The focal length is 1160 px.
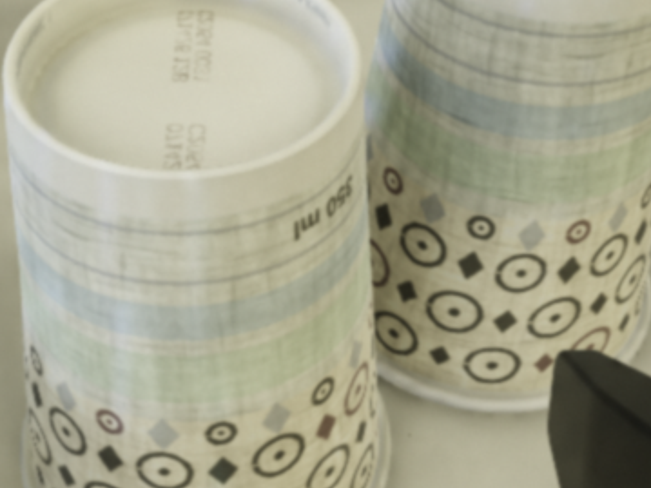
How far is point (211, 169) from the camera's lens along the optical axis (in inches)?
6.87

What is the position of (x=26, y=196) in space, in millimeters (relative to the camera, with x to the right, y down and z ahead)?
(-50, -8, 191)

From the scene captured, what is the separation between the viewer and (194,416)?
208 millimetres

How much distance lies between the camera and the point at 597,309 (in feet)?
0.900

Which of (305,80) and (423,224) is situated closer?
(305,80)

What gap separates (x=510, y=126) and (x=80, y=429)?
0.340ft

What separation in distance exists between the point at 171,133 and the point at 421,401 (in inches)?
4.78

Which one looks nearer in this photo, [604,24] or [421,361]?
[604,24]

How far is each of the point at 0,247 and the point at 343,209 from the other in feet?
0.496

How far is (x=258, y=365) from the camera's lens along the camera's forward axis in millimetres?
204

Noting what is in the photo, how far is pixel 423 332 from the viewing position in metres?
0.277

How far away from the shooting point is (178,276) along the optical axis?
186 mm

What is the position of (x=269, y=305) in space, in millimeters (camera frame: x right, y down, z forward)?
(-10, 10, 196)

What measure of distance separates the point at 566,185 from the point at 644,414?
14.6 centimetres

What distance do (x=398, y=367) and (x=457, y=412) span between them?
0.72 inches

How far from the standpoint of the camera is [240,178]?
0.176 metres

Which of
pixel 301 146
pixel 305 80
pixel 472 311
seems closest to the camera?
pixel 301 146

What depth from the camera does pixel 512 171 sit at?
24.1 cm

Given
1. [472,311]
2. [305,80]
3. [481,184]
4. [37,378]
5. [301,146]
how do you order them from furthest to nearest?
[472,311] > [481,184] > [37,378] > [305,80] > [301,146]

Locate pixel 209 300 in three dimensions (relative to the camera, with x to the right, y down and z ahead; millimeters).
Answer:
(-19, 9, 191)

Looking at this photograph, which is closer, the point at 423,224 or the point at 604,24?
the point at 604,24

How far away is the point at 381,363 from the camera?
0.290 meters

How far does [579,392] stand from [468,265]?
14.7cm
